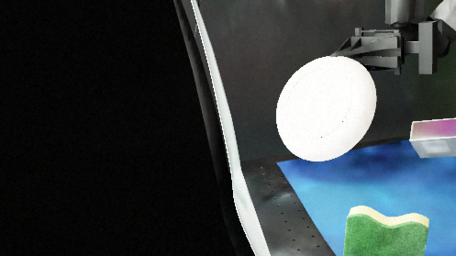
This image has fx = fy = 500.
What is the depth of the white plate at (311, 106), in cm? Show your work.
True span: about 19.2 cm
Edge pixels: (287, 147), (365, 68)
Apparent span = sqrt((365 - 287)^2 + (147 - 68)^2) = 111 px
Depth = focal length * true span / apparent span = 500 * 19.2 / 111 = 86.5 cm
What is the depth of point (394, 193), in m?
0.860
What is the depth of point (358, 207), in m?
0.660
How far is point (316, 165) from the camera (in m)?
1.003
